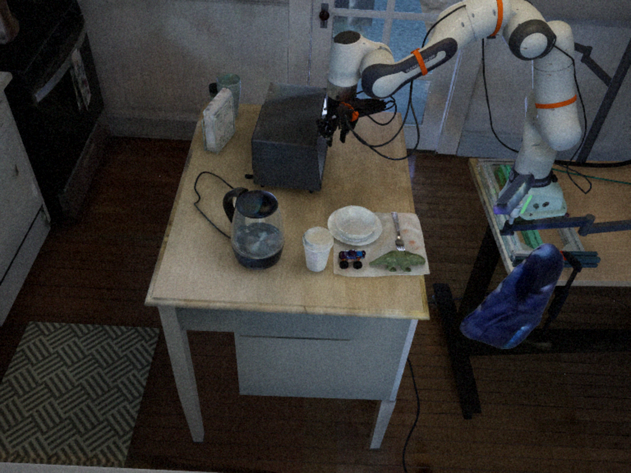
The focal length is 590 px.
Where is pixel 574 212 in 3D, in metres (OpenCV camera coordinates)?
(0.905, -0.085, 2.059)

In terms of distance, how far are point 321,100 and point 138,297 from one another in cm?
137.1

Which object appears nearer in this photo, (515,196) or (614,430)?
(515,196)

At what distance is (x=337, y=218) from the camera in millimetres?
1854

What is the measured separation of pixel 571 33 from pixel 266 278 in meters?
1.064

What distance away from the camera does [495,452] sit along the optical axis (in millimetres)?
2326

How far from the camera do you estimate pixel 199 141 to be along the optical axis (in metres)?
2.165

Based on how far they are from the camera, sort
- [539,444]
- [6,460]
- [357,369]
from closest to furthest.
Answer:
1. [357,369]
2. [6,460]
3. [539,444]

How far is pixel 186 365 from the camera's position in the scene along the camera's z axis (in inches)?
74.47

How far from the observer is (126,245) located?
3017 mm

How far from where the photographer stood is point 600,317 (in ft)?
9.319

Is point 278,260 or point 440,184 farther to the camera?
point 440,184

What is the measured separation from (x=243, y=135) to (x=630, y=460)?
6.486 feet

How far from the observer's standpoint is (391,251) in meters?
1.737

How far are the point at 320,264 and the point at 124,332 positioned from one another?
130.9 centimetres

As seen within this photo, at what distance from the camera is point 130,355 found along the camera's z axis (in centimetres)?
254.5

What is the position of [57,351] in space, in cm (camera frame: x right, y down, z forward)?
(-111.4, 49.8, 254.1)
